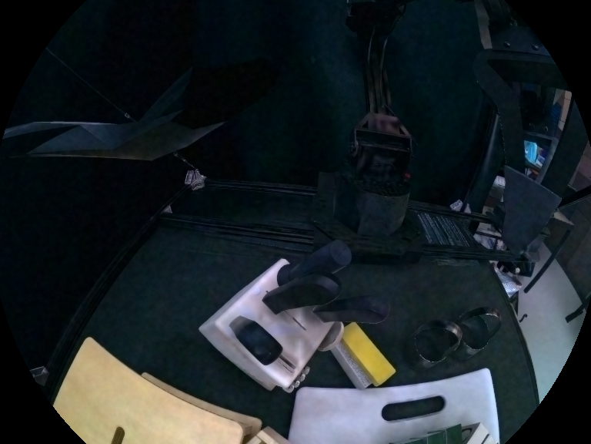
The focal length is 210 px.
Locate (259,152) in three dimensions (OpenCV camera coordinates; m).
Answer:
(-0.089, -0.173, 0.497)

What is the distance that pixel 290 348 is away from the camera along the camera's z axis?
4.73 inches

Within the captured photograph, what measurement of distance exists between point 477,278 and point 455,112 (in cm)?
36.3

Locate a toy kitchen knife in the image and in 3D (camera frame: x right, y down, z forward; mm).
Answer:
[313, 291], at (9, 34, 97)

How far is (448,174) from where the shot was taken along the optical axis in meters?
0.45

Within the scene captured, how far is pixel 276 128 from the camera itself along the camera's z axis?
448mm

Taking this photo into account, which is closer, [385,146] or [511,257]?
[385,146]

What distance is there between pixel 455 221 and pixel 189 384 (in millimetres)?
647

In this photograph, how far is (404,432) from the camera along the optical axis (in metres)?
0.12

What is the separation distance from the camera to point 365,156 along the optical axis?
0.29 m

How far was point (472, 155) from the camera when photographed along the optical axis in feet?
1.30

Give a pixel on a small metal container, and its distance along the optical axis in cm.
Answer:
(438, 338), 20.3 cm

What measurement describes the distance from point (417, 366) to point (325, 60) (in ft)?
1.92

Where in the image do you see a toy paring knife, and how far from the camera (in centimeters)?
(348, 307), 11.3 centimeters

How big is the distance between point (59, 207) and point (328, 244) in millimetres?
360

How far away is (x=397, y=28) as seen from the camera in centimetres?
28.4

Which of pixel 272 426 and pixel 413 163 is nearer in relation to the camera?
pixel 272 426

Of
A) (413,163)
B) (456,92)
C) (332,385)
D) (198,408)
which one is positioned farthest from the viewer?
(413,163)

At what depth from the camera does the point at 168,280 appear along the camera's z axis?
11.20 inches

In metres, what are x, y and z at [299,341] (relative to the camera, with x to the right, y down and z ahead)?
(0.003, 0.080, 0.126)
